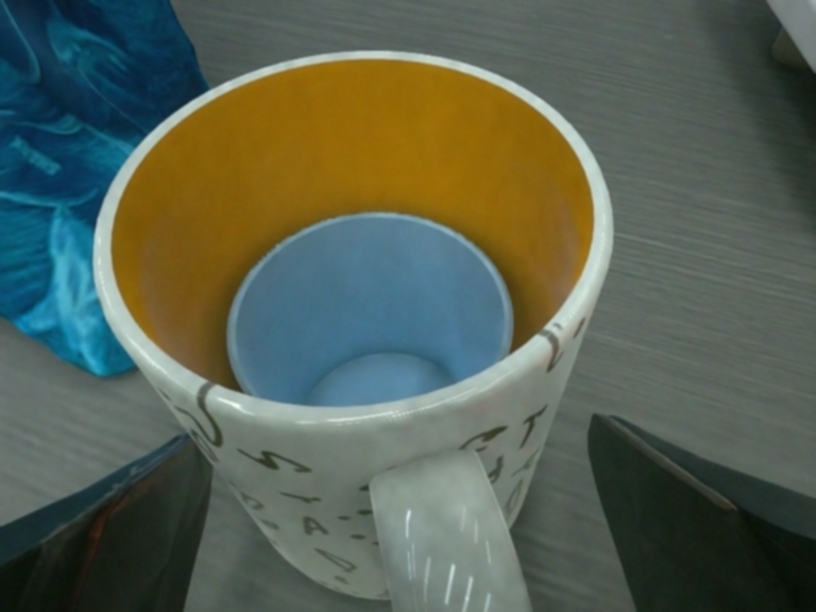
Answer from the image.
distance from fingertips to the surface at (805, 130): 10.7 inches
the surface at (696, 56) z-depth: 13.2 inches
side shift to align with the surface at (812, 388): right 5.7 inches
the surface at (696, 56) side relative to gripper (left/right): right
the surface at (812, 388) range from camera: 8.5 inches
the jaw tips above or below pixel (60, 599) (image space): above
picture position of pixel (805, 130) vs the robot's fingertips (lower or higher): higher
